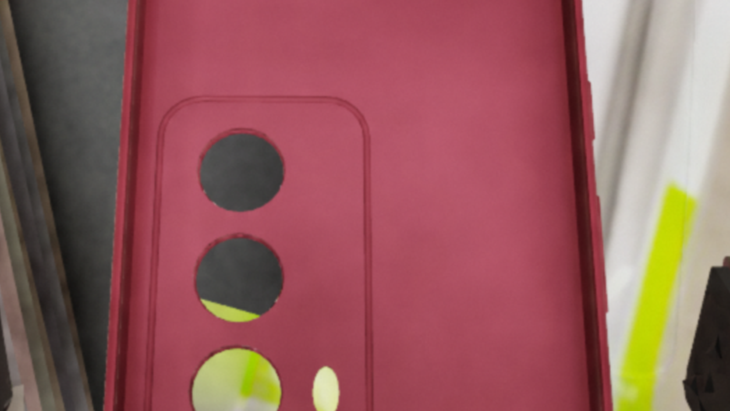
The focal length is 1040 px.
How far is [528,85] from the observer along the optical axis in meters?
0.184

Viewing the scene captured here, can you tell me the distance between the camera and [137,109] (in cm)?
17.8

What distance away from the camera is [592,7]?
0.891 feet

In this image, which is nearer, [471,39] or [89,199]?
[471,39]

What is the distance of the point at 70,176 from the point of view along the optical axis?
0.393 m

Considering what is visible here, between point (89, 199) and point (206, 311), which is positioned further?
point (89, 199)

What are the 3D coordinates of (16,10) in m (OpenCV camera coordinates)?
(-0.139, -0.078, 0.412)

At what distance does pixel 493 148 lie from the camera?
180 mm

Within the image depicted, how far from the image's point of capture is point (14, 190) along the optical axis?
1.148ft

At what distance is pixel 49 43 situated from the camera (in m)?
0.408

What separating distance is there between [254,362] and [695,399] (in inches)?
4.73

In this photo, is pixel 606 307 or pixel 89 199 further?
pixel 89 199

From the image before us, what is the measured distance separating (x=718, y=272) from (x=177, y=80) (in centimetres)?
9.5

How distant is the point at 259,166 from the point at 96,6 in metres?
0.095

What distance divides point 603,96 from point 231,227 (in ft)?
0.412

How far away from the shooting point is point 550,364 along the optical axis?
170 millimetres

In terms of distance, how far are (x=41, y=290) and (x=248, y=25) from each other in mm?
189

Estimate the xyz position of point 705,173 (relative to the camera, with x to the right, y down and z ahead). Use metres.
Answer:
(0.084, -0.008, 0.260)

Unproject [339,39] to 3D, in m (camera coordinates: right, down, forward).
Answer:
(-0.005, -0.029, 0.185)

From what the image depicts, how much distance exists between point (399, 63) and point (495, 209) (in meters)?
0.031

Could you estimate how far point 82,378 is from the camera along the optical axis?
363mm
